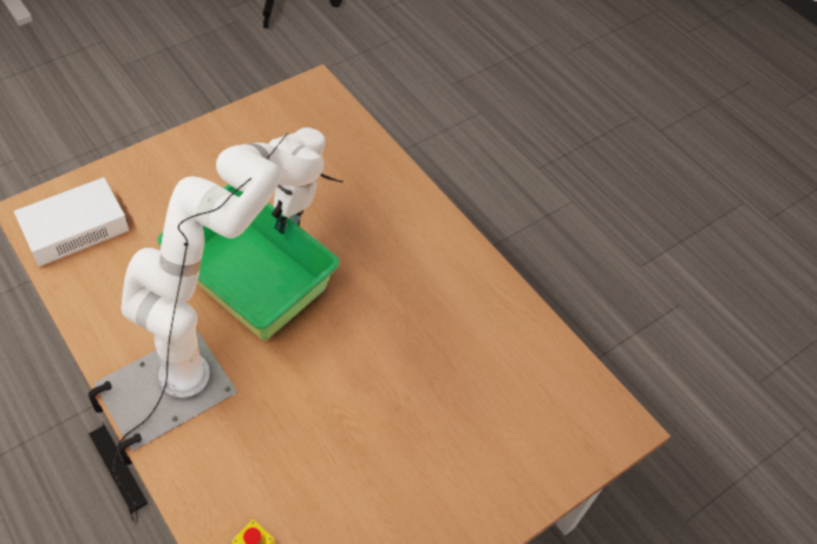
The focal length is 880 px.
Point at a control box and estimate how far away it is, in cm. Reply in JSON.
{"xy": [66, 224], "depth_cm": 239.4}
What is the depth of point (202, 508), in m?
2.028
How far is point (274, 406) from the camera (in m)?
2.185
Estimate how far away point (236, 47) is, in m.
4.046
